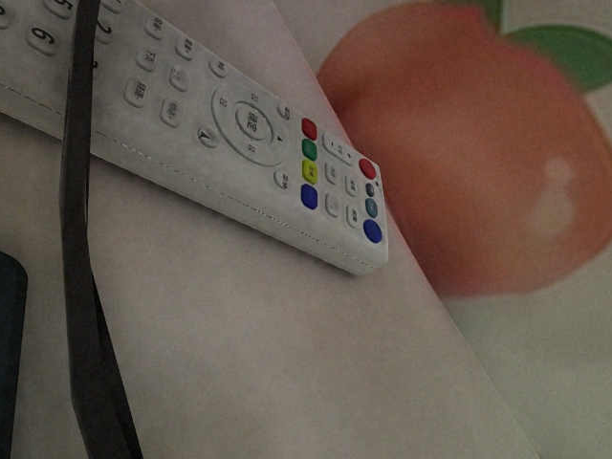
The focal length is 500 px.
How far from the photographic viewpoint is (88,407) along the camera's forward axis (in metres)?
0.06

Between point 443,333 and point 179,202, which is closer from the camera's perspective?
point 179,202

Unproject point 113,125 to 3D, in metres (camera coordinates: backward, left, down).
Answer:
(-0.126, 0.048, -0.026)

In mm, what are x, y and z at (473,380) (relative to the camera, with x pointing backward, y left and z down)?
(-225, -76, 68)

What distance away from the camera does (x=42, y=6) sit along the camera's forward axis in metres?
0.12

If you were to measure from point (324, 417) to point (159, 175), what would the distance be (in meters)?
0.09

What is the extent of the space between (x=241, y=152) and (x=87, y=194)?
6.0 cm

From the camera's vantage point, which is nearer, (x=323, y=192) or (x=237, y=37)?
(x=323, y=192)

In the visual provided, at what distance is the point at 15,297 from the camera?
0.308 ft

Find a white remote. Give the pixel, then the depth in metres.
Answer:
(209,160), 0.140 metres

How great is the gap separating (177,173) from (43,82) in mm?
39

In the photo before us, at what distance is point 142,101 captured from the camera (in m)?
0.13

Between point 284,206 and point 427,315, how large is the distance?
0.330 ft

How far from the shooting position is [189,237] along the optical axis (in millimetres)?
150

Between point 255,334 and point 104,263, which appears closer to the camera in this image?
point 104,263

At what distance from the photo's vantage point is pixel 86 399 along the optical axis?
0.07 meters

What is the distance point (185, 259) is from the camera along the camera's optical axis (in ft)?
0.48

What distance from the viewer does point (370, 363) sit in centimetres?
18.1
